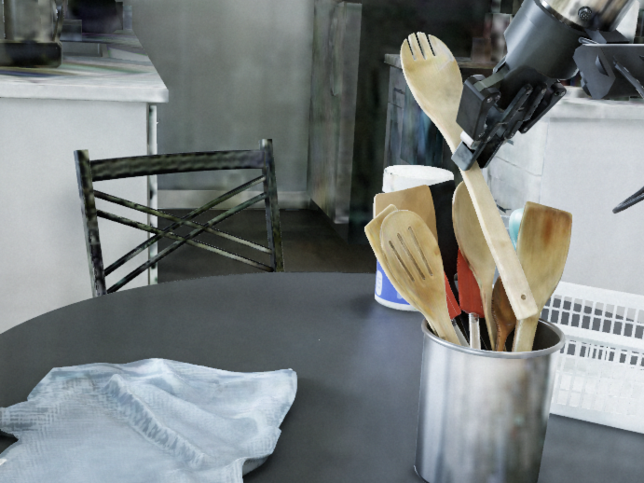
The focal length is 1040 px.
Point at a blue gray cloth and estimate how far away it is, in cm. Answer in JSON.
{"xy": [83, 449], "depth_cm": 107.1}
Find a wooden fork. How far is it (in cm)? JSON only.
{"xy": [438, 88], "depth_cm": 101.9}
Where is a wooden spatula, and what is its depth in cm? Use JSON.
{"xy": [374, 231], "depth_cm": 97.9}
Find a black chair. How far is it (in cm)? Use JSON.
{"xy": [95, 266], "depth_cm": 201.9}
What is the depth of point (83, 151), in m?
1.990
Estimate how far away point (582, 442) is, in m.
1.182
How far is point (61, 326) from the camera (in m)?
1.438
